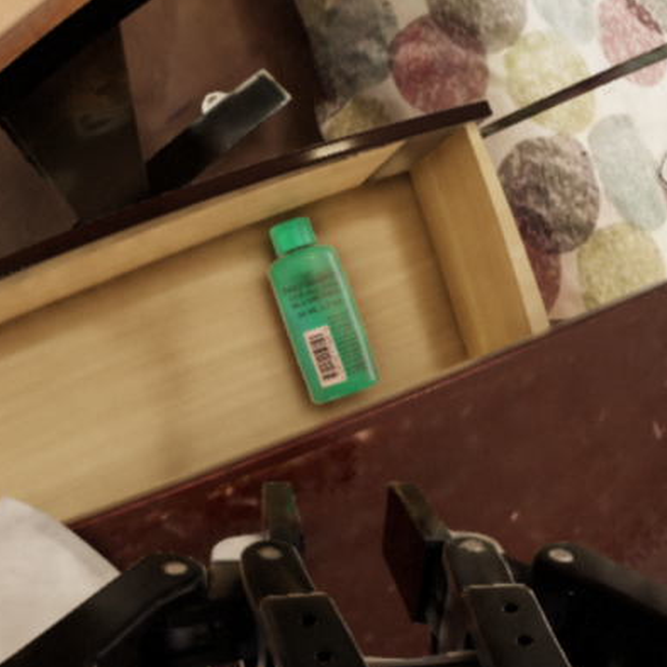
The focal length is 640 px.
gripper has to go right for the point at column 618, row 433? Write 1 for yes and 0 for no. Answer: 1
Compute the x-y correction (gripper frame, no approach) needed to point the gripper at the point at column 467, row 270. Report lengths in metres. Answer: 0.099 metres right, 0.057 metres up.
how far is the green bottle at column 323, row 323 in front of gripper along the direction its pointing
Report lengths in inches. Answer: 6.8 inches.
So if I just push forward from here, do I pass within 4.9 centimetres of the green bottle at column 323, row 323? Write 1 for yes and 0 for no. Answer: 1
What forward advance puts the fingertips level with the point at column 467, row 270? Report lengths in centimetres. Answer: 17.7 centimetres.
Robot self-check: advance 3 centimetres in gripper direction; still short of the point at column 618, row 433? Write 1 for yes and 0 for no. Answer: 1
